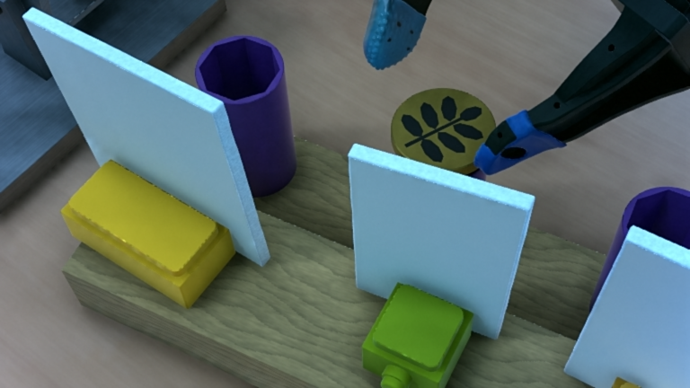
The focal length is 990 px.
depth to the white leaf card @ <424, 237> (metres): 0.339
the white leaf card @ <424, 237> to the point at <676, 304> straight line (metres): 0.087
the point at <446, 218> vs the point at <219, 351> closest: point at <446, 218>
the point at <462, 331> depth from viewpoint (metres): 0.364
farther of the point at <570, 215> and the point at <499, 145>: point at <570, 215>
